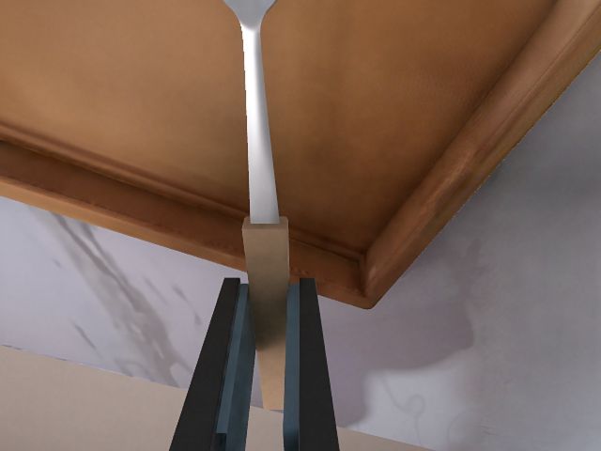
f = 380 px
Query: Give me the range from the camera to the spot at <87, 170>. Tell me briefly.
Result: Roughly 13.3 cm from the viewpoint.
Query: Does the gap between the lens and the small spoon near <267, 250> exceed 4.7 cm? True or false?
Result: True.
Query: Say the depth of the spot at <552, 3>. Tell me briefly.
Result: About 10.1 cm from the camera.
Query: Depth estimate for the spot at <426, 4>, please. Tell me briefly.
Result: About 10.2 cm.
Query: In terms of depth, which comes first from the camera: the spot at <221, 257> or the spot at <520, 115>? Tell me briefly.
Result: The spot at <520, 115> sits closer.
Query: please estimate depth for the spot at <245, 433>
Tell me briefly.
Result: Estimated at 9.5 cm.
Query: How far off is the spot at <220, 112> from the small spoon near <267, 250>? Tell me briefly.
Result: Looks like 5.4 cm.
